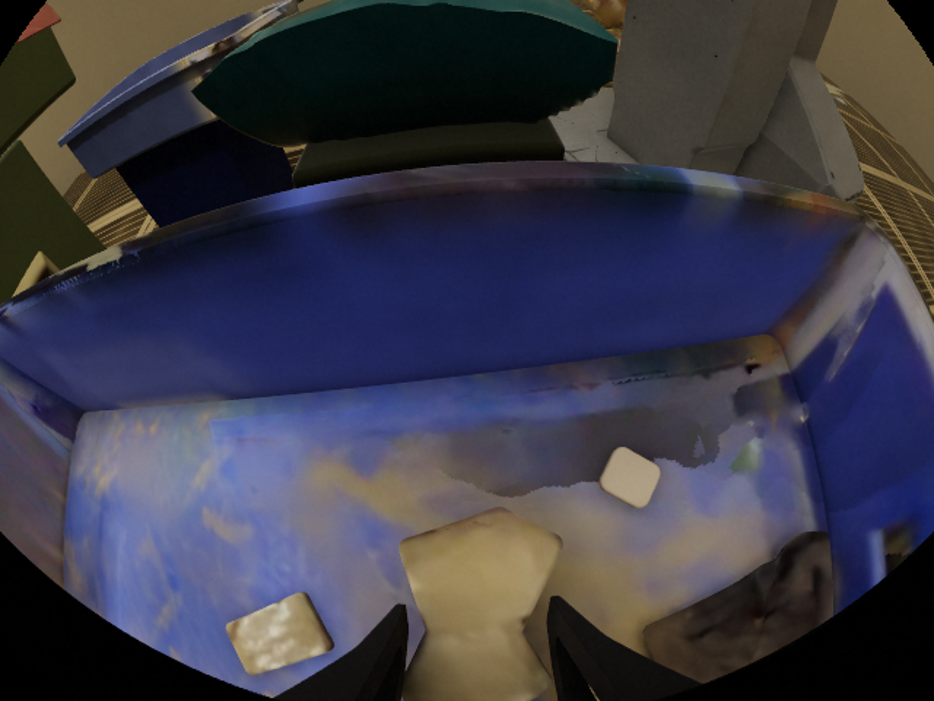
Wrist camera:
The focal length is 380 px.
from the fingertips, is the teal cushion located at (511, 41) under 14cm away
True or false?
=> False
